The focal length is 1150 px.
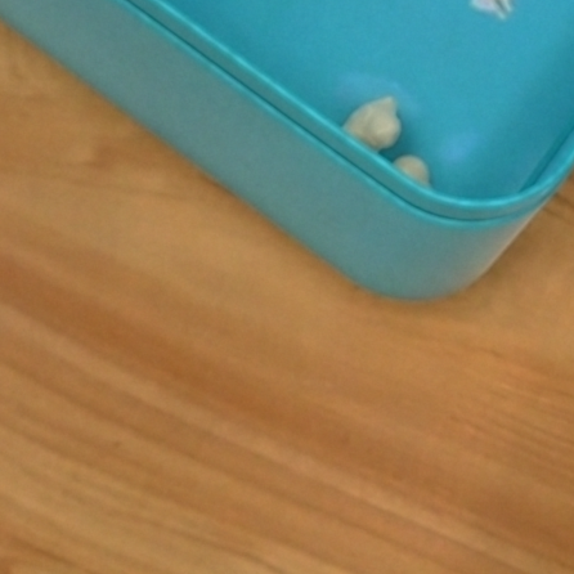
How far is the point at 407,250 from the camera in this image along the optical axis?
0.699 feet

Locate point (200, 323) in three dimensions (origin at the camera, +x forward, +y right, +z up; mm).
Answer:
(242, -18, -8)

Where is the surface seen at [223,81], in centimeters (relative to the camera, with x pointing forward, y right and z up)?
(19.9, -1.1, 3.6)

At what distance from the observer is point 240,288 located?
244 mm

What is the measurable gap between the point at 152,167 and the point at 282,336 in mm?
46

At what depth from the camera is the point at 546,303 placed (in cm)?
24.9

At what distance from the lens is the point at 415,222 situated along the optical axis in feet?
0.651

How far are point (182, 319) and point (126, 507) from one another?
0.039m

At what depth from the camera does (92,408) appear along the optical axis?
0.236 metres

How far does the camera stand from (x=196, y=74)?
0.204m

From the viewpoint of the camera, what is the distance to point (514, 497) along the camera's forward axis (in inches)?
9.42

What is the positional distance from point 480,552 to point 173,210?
0.308 feet

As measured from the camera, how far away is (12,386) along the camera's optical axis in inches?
9.26

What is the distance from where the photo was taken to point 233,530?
233 millimetres

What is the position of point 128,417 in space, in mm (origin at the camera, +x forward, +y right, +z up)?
(236, -32, -26)
